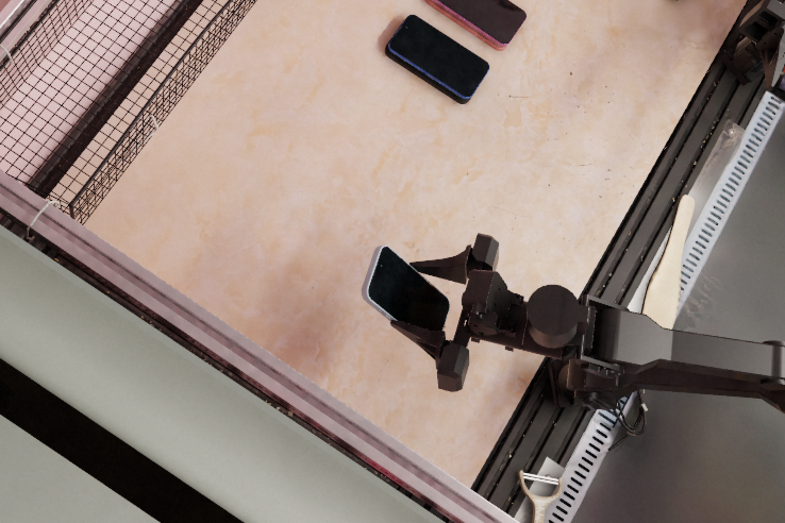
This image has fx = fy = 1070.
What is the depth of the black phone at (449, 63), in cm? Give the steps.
Actual size ≈ 14.7 cm
Opposite edges: (397, 29), (480, 83)
Size in the image = √((480 - 397)² + (83 - 29)²) = 99 px
Distance = focal length × actual size / size in the image = 1070 × 14.7 / 99 = 158.9 cm
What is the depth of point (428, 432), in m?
1.452
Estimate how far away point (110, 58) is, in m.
1.510
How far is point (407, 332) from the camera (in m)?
1.261
